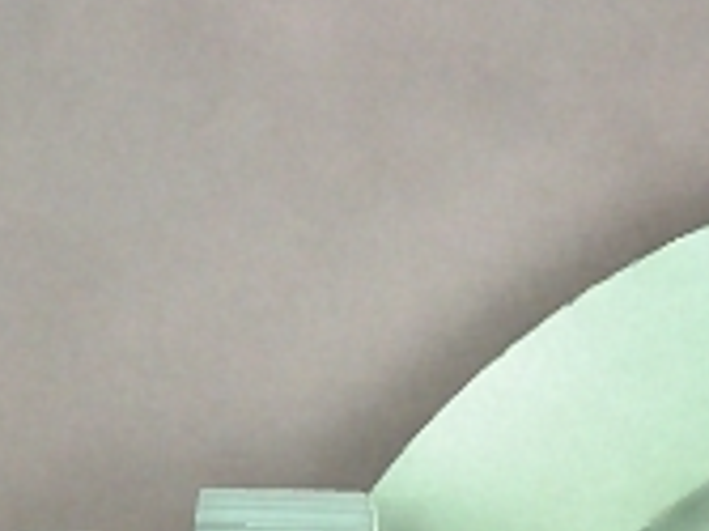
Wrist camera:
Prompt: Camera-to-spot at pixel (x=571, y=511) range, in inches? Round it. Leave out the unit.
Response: 7

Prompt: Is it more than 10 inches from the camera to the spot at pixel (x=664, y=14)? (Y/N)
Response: N.

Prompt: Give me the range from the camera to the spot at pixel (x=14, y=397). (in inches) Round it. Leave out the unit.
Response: 8

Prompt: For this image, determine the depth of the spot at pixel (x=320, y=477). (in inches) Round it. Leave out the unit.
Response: 8

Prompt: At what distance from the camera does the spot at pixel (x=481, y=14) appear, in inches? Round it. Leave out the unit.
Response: 8

